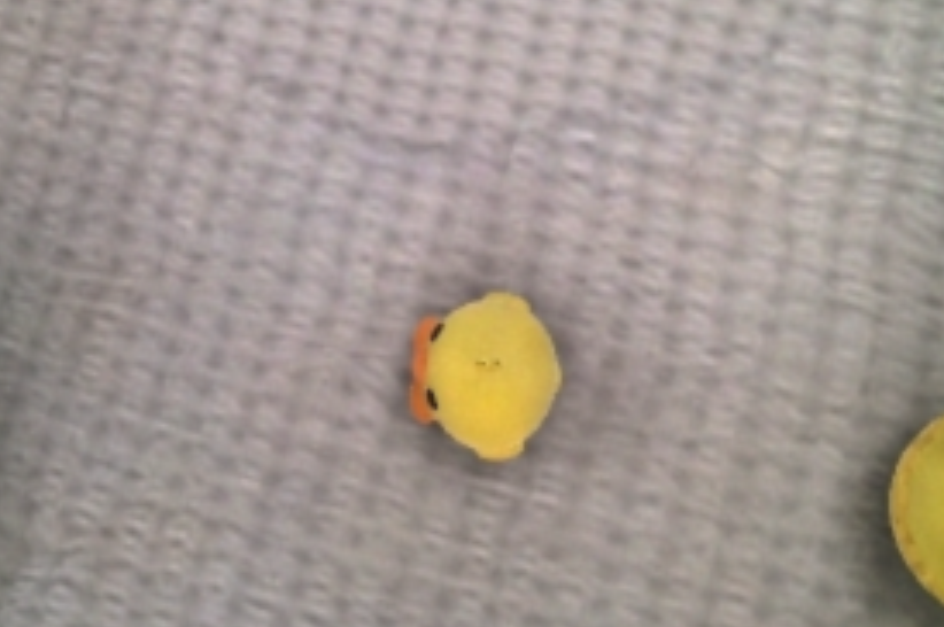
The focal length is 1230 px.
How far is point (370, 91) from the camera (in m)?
0.313
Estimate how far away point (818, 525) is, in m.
0.280
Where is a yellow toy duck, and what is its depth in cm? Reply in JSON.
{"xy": [490, 366], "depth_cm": 25.9}
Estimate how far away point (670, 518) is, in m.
0.284
